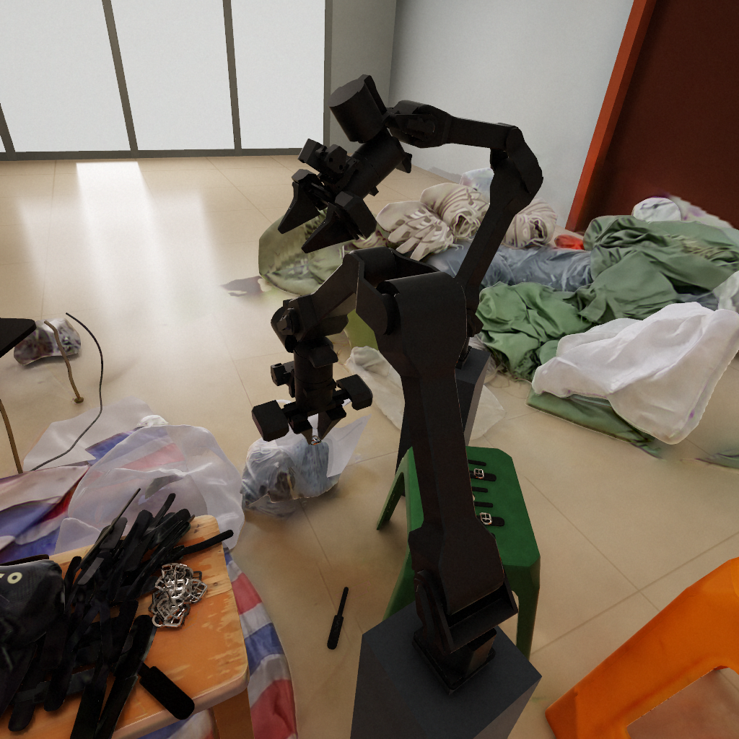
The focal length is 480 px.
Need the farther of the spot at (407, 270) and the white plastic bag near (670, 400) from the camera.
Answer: white plastic bag near (670, 400)
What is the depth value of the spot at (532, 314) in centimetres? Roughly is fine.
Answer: 184
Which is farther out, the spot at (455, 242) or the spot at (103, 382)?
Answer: spot at (455, 242)
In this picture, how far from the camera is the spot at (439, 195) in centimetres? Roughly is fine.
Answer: 228
